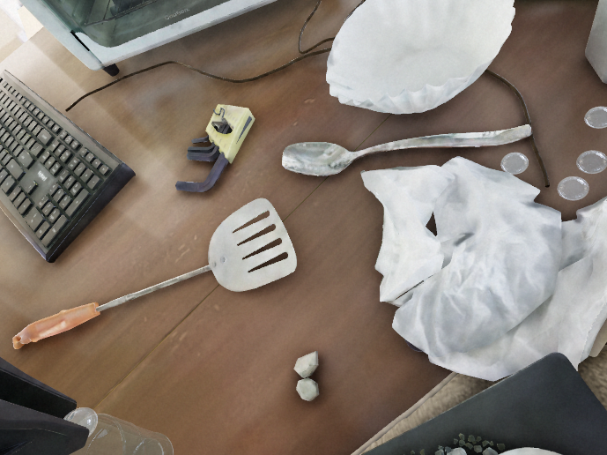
Depth comparison of the clear round disc at column 574, row 192 and the black keyboard at column 40, row 193: the farther is the black keyboard.
The estimated depth of the spot at column 217, row 296 from the camera is 346mm.
The white crumpled plastic bag at column 470, row 306 sits 233mm from the camera.
The camera depth at the spatula at column 220, row 260 is 351mm.
From where the picture was taken, the spot at column 440, row 148 is about 340mm away.
Seen from the camera, the spot at column 16, row 287 lies at a depth of 446mm.
